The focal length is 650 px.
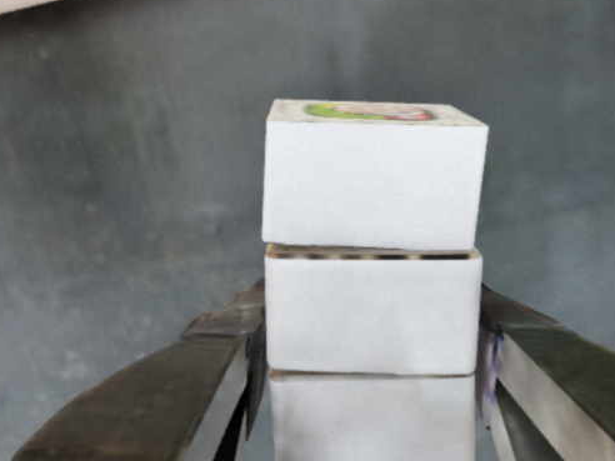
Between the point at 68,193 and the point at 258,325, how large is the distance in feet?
0.319

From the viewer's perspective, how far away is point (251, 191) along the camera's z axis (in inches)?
7.63

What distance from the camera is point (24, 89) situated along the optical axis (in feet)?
0.603

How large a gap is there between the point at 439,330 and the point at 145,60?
0.116 meters

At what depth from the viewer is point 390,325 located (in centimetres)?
11.3

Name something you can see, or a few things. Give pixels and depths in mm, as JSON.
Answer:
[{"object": "white block", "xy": [305, 312], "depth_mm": 113}]

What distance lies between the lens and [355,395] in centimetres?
12.0

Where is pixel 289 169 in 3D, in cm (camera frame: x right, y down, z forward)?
(-0.3, -1.0, 10.7)

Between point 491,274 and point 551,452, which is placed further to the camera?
point 491,274

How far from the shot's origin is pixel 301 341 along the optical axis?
4.53 inches

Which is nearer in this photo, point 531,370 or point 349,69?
point 531,370

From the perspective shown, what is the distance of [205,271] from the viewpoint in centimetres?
20.2

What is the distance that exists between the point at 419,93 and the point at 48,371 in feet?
0.480

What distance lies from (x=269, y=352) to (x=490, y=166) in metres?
0.104

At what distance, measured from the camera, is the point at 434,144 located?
0.107 meters

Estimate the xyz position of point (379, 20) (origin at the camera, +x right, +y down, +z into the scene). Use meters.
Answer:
(0.020, -0.058, 0.179)

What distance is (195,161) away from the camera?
19.1cm
